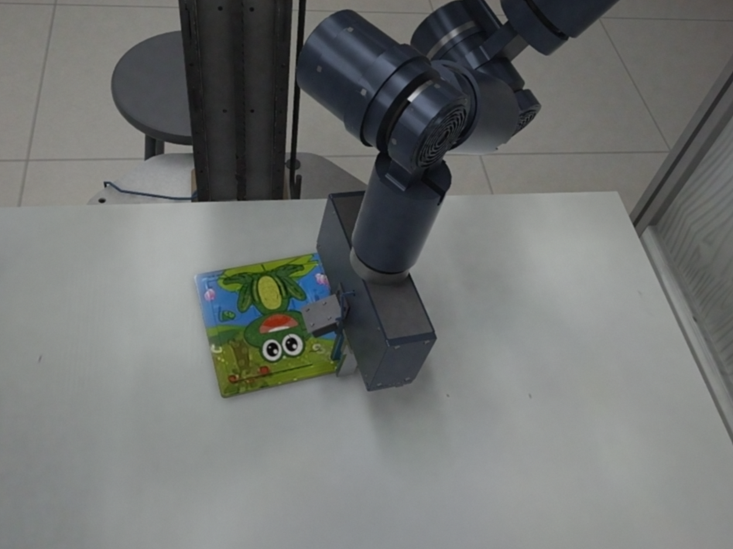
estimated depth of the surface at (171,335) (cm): 72.0
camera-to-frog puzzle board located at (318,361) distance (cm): 72.1
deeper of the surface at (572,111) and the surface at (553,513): surface at (572,111)
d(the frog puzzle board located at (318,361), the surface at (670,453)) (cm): 36.5
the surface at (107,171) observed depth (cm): 181.2
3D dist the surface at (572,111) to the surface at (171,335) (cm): 177.2
